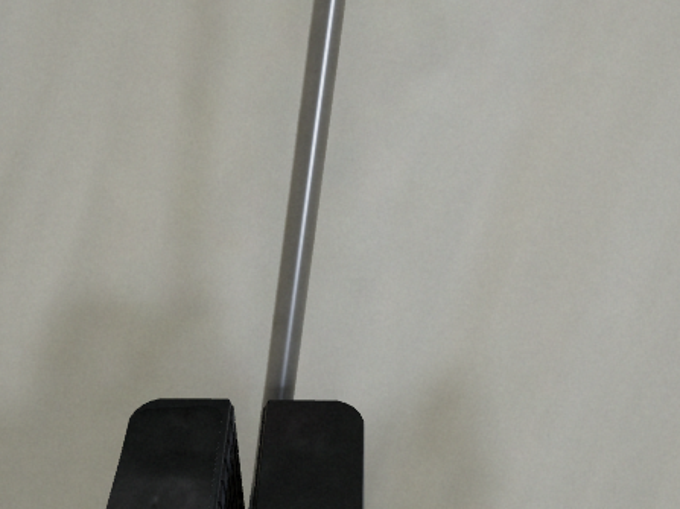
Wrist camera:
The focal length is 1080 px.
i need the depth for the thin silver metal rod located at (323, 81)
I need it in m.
~0.085 meters
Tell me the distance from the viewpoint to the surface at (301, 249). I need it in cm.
~8.7 centimeters
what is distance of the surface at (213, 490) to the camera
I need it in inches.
~3.1 inches
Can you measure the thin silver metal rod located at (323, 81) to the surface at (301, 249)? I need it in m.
~0.014 meters
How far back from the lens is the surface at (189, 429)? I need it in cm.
~8.3 centimeters
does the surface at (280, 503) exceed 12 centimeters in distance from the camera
no
